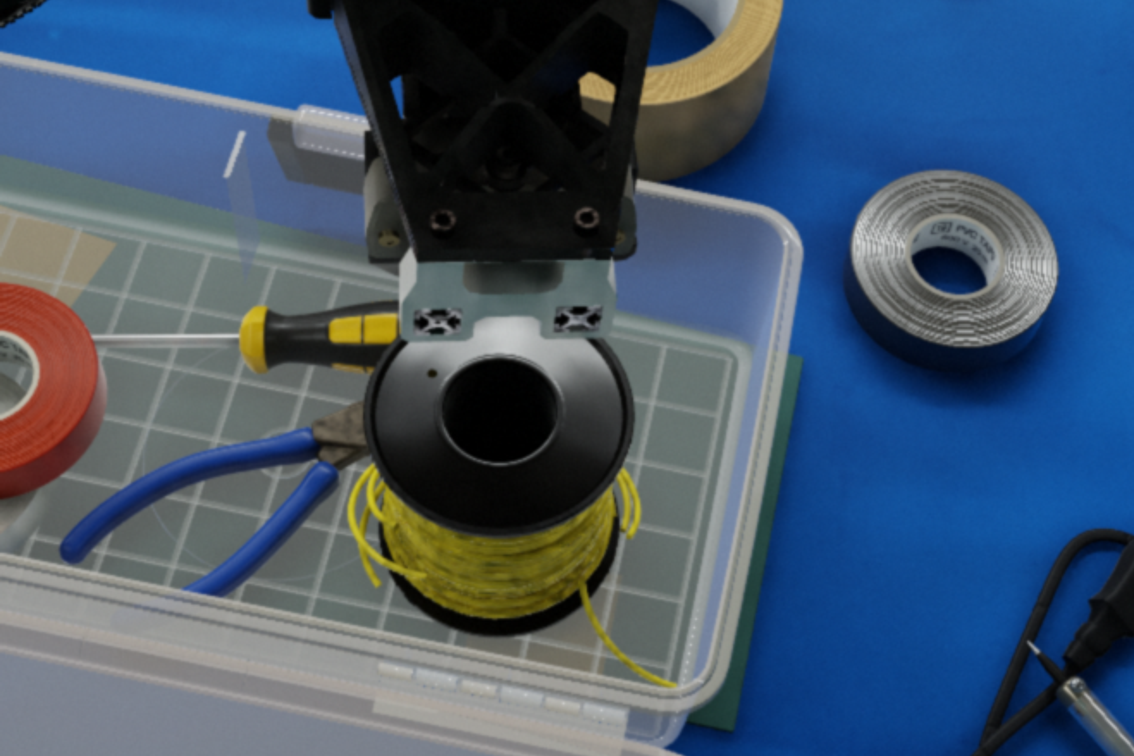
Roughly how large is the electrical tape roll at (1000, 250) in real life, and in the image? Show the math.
Physical span ≈ 7.5 cm
Edges: (855, 223), (1042, 317)
Apparent span = √((1042 - 855)² + (317 - 223)²) = 209 px
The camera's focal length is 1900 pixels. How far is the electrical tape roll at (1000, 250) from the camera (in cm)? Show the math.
Depth = focal length · physical span / apparent span = 1900 · 7.5 / 209 = 68.2 cm
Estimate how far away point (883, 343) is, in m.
0.687
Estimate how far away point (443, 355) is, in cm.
57.5
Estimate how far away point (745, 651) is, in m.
0.630
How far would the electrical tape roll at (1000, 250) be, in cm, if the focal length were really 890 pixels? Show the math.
Depth = focal length · physical span / apparent span = 890 · 7.5 / 209 = 31.9 cm
